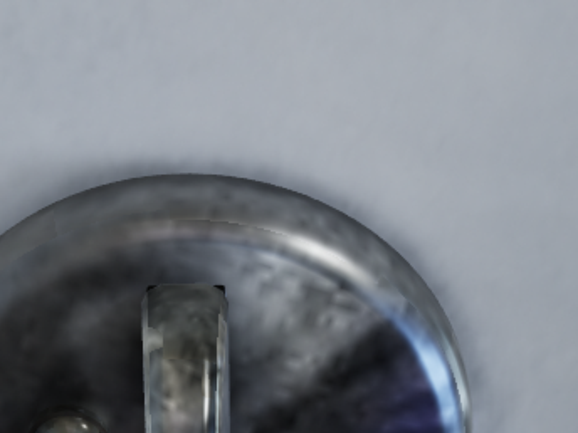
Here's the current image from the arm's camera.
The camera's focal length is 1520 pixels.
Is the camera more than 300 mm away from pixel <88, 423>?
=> no
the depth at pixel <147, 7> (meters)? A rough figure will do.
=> The range from the camera to pixel <147, 7> is 0.15 m.
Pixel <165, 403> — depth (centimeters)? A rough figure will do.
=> The distance from the camera to pixel <165, 403> is 14 cm.
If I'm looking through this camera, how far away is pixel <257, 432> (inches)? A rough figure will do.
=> Looking through the camera, pixel <257, 432> is about 6 in away.
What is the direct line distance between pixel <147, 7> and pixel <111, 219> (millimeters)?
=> As the crow flies, pixel <147, 7> to pixel <111, 219> is 21 mm.
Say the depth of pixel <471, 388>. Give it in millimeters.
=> The distance between the lens and pixel <471, 388> is 171 mm.
